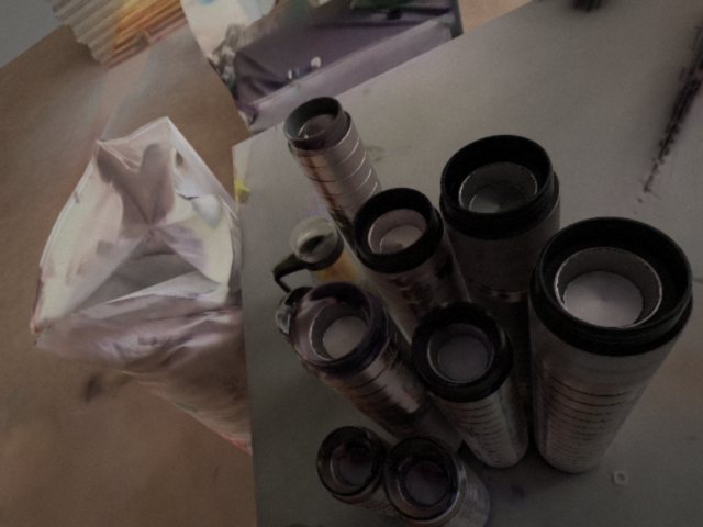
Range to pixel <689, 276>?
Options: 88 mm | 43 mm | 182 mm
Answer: 182 mm
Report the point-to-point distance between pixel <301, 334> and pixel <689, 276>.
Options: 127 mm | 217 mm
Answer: 217 mm
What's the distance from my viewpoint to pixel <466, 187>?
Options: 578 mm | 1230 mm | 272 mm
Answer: 272 mm
